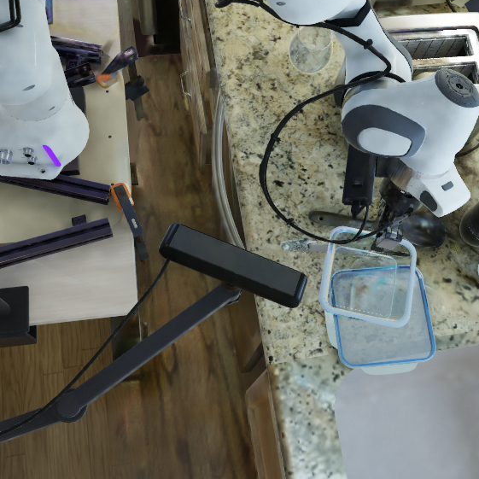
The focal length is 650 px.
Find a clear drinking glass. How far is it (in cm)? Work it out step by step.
Position in the image: (310, 44)
Endpoints: (288, 50), (332, 50)
Size in the image = 332 - 288 = 44 px
Physical size ≈ 8.5 cm
Distance from the camera = focal length × physical size / size in the image = 650 × 8.5 / 44 = 125.6 cm
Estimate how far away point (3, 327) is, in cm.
109.0
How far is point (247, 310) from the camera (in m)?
1.463
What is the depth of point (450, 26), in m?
1.136
